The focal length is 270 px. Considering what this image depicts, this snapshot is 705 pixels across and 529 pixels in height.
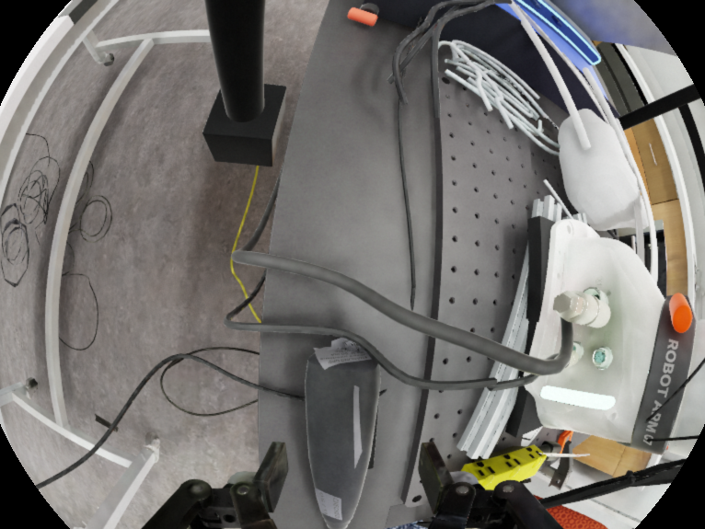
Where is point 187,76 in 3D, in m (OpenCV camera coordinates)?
(-0.757, -0.861, 0.841)

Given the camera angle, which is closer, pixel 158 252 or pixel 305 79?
pixel 305 79

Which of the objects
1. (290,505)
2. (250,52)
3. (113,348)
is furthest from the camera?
(113,348)

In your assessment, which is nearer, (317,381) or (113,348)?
(317,381)

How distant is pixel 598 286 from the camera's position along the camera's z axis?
15.2cm

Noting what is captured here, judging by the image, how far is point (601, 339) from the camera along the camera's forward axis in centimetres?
13.6

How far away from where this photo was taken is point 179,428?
2.446 feet

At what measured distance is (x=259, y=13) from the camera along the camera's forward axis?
0.291 ft

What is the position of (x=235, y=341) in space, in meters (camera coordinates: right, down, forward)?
(-0.410, 0.270, 0.842)

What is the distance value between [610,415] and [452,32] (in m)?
0.430

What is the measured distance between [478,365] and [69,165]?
1596 mm

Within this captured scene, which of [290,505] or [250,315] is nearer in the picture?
[290,505]

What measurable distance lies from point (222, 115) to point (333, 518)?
1.125ft

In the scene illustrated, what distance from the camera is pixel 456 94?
0.228 meters

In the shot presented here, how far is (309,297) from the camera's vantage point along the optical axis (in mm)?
188

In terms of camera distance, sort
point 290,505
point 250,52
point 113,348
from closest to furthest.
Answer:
point 250,52 < point 290,505 < point 113,348

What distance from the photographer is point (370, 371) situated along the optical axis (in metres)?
0.143

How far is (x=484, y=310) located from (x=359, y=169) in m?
0.161

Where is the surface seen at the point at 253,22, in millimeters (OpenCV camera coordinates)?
(-52, -128, 92)

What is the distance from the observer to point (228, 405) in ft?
2.662

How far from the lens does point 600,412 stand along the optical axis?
0.114 meters

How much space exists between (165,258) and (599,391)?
1099 millimetres

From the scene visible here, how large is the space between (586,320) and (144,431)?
1321mm
